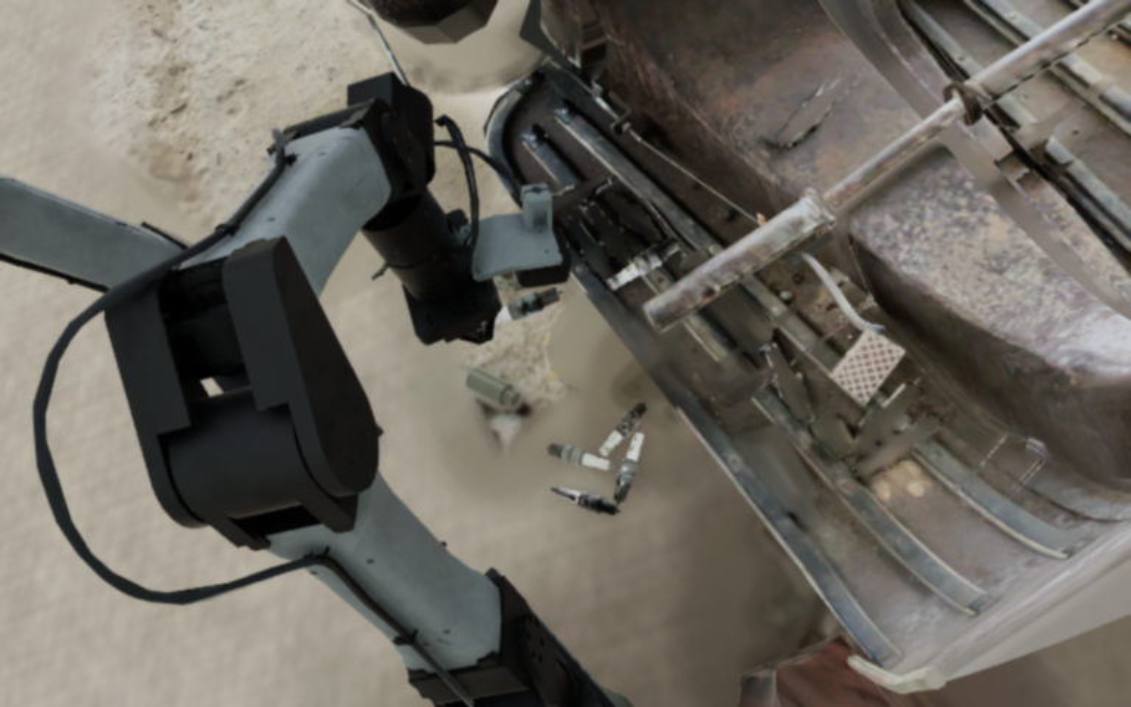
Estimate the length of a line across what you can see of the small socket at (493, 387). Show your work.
Actual size: about 6.6 cm
Opposite edges: (467, 375), (518, 400)
Size in pixels = sqrt((518 - 467)^2 + (400 - 375)^2) = 57 px
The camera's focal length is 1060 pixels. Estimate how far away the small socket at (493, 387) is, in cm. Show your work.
Depth = focal length * actual size / size in pixels = 1060 * 6.6 / 57 = 122.7 cm
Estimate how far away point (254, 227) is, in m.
0.53
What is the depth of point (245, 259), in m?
0.48
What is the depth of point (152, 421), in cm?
49.7
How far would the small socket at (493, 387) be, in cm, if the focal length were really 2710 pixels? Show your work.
Depth = focal length * actual size / size in pixels = 2710 * 6.6 / 57 = 313.8 cm
